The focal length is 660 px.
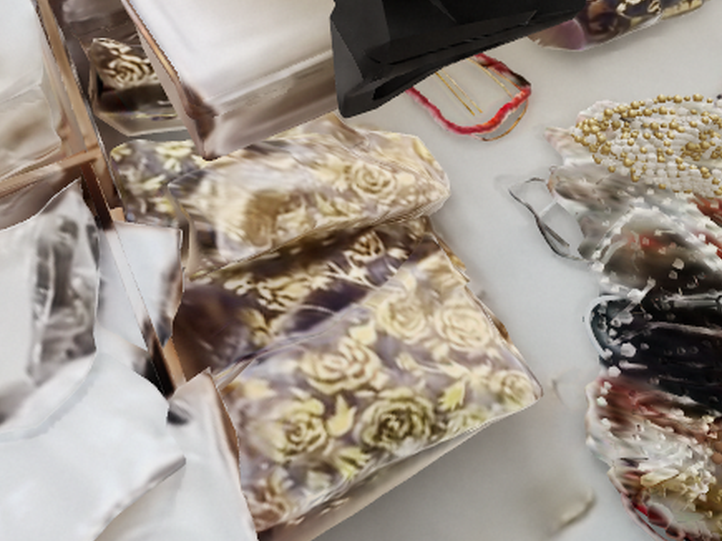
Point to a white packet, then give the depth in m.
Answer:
(12, 347), 0.257 m

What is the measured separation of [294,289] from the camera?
31.4 centimetres

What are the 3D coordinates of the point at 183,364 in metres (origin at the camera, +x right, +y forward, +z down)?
(-0.079, 0.292, 0.039)

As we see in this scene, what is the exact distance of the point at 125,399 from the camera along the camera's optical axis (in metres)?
0.256

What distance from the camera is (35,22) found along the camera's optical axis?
1.100 feet

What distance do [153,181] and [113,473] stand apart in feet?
0.502

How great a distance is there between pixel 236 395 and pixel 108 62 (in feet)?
0.684

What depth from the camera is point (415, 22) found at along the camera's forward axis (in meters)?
0.140

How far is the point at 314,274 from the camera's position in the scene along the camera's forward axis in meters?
0.317

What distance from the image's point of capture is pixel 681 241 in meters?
0.353

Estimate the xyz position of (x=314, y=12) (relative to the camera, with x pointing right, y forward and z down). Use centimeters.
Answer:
(-1.5, 20.5, -8.5)

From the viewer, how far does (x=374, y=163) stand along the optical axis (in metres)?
0.335

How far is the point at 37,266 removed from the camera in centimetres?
27.3
